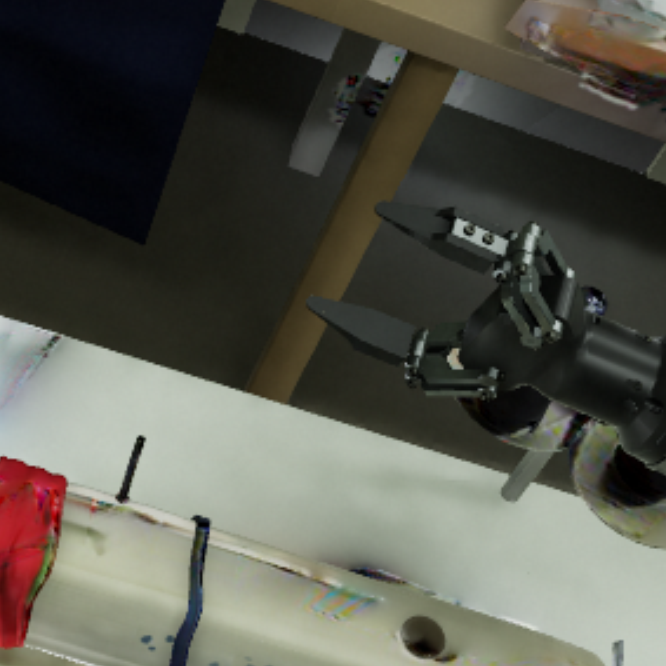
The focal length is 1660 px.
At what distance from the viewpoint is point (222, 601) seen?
877mm

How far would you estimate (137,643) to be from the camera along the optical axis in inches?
34.51

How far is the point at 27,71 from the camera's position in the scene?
176.7cm

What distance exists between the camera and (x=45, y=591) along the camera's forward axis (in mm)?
860

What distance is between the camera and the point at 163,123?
1.787m

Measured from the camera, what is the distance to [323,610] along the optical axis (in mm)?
894

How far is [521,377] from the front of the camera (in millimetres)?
854

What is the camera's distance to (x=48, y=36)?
1.723m
